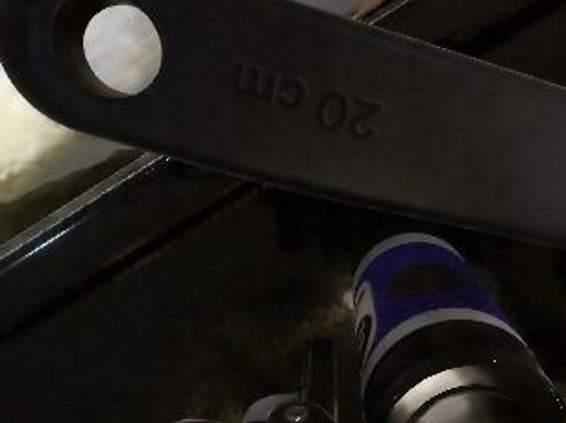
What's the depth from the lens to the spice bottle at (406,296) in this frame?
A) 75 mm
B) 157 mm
B) 157 mm

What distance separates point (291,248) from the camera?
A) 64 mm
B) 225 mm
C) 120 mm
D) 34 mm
B) 225 mm

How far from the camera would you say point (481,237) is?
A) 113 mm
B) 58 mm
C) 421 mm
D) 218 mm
D) 218 mm

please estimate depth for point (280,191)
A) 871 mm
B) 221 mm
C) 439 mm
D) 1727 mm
B) 221 mm

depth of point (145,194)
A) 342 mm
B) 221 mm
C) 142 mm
B) 221 mm

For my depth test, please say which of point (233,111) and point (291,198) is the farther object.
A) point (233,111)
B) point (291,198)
B) point (291,198)

